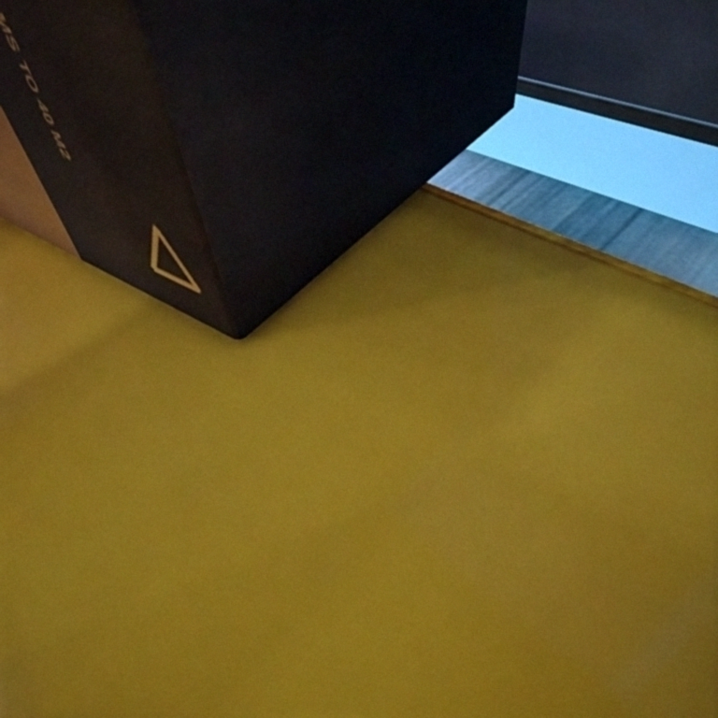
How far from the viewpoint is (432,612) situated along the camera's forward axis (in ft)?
0.598

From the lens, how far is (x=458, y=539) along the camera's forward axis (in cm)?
19.8

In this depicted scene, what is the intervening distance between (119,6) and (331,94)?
101mm

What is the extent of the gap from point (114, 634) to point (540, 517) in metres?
0.147

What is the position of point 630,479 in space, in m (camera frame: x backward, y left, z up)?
(-0.209, -0.098, -0.043)

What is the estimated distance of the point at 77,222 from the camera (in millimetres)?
297

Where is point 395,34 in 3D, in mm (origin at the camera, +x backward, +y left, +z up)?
(-273, -17, 154)

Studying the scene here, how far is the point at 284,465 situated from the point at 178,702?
8.5cm

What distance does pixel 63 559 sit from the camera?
0.205m

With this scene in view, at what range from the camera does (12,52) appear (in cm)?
22.7

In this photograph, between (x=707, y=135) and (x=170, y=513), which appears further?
(x=707, y=135)

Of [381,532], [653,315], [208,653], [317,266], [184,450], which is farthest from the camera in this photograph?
[317,266]

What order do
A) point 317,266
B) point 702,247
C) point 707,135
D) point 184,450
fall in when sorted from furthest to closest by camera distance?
1. point 702,247
2. point 707,135
3. point 317,266
4. point 184,450

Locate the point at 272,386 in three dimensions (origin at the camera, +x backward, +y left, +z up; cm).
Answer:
(-25.3, 3.8, -1.2)

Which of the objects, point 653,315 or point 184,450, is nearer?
point 184,450

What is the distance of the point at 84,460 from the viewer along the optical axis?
234 mm

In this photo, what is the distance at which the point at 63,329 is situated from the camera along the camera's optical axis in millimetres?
291

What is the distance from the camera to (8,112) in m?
0.263

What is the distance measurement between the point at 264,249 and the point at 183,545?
0.129m

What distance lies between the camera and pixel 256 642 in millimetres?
180

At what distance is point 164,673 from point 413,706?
0.249ft

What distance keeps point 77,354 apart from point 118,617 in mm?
136

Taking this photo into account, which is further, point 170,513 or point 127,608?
point 170,513
